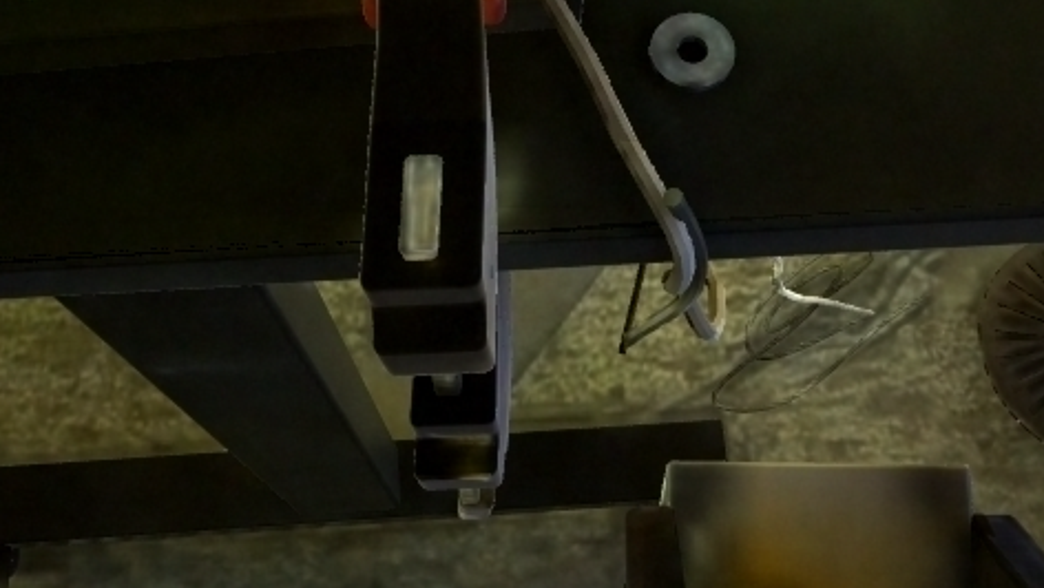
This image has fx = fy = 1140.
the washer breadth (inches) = 0.7
